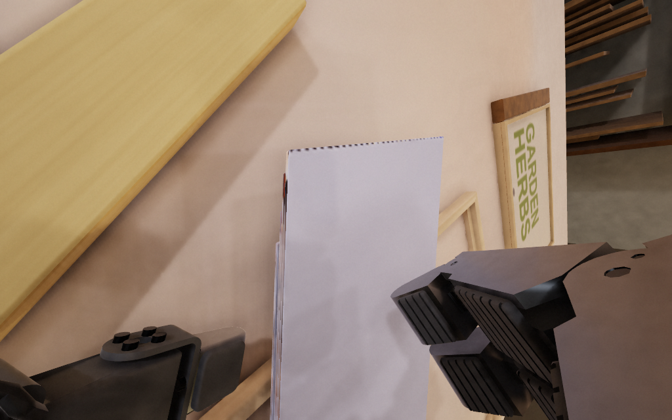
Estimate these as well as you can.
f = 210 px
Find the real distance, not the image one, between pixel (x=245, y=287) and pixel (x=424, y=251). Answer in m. Best guess: 0.130 m.
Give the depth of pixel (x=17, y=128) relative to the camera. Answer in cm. 6.6 cm from the camera.
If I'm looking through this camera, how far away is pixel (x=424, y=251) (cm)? That's 16.3 cm.
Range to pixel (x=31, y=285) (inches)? Pixel (x=31, y=285) sits about 2.7 in away.
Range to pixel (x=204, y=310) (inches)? Estimated at 4.5 in.
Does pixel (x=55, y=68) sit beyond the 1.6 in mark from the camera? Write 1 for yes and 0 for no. 1
